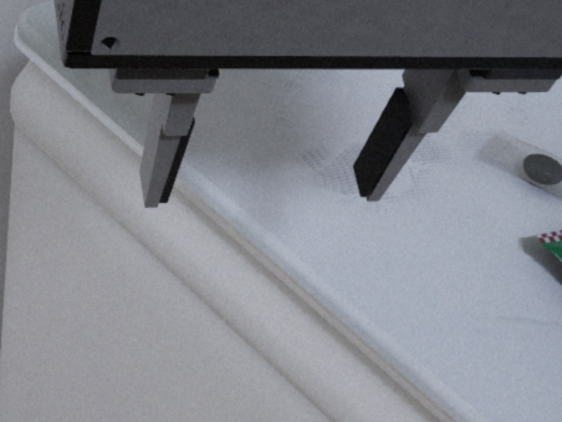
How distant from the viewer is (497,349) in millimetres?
534

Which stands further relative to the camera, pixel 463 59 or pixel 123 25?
pixel 463 59

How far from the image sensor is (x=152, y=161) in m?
0.383

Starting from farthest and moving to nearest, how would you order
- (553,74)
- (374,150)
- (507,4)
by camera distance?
(374,150) > (553,74) > (507,4)

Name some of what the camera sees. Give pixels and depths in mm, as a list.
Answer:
- small translucent candy packet (538,161): 616 mm

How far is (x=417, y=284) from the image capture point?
55.5 centimetres

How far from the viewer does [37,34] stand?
25.32 inches

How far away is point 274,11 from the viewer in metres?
0.304

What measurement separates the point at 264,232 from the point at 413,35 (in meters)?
0.249

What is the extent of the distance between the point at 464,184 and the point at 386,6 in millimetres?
312

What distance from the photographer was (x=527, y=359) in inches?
20.98

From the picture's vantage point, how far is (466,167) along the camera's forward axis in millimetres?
625

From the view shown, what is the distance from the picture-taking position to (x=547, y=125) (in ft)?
2.180

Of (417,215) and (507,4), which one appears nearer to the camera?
(507,4)

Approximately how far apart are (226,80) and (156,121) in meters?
0.273

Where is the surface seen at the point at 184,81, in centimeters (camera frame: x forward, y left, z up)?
(32.7, 2.4, 3.3)

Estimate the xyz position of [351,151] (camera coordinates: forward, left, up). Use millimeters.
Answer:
(617, -33, 28)

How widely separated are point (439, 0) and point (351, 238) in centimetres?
26.5
